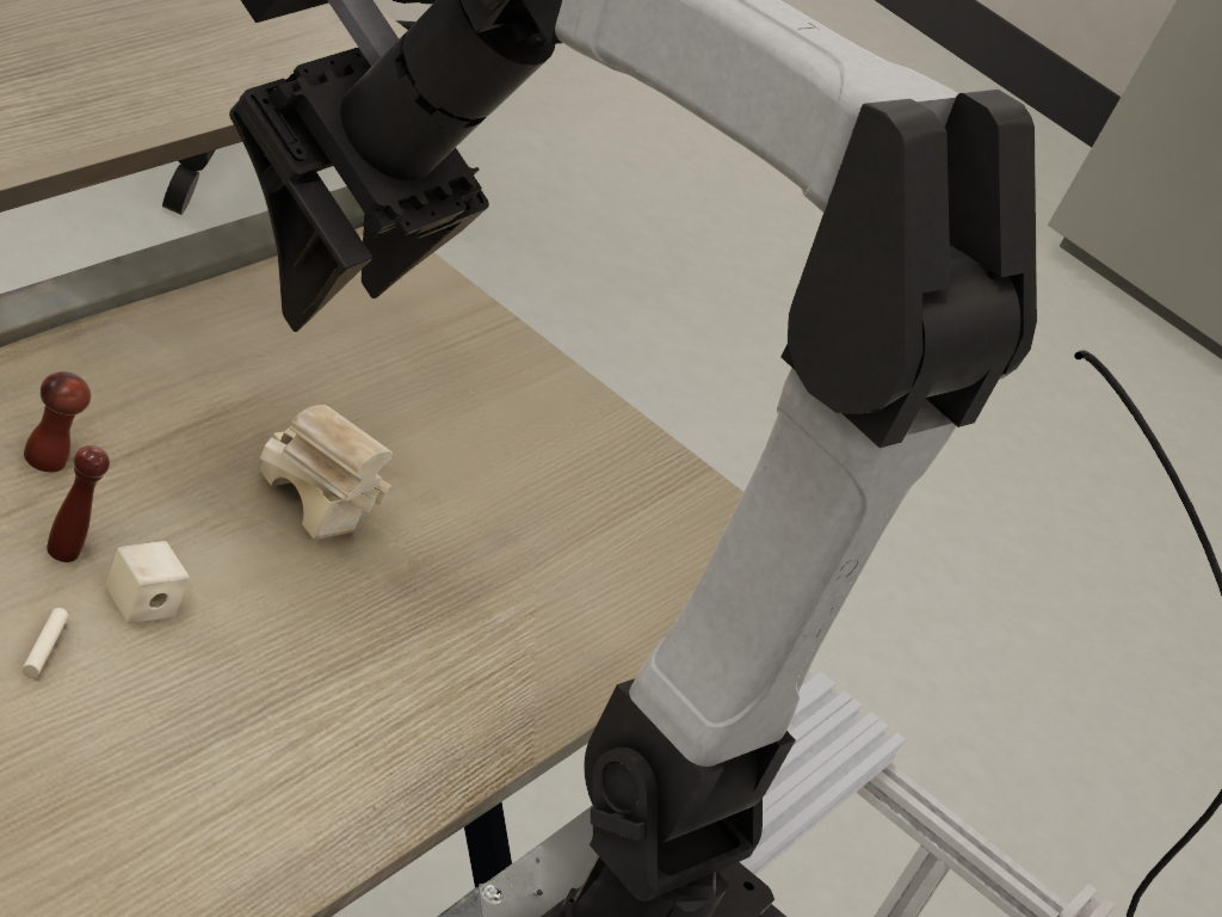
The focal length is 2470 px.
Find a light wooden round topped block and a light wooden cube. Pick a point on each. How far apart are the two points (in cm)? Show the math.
Light wooden round topped block: pixel (347, 473), depth ~ 138.5 cm
Light wooden cube: pixel (147, 568), depth ~ 129.0 cm
Gap in the image plane ~ 10.7 cm
Depth gap = 138.5 - 129.0 = 9.5 cm
Straight-line distance = sqrt(gap in the image plane**2 + depth gap**2) = sqrt(10.7**2 + 9.5**2) = 14.3 cm
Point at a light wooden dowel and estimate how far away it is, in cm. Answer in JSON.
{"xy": [48, 638], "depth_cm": 125.4}
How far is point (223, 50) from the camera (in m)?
1.542
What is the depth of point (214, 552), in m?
1.369
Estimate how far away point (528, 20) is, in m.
1.148
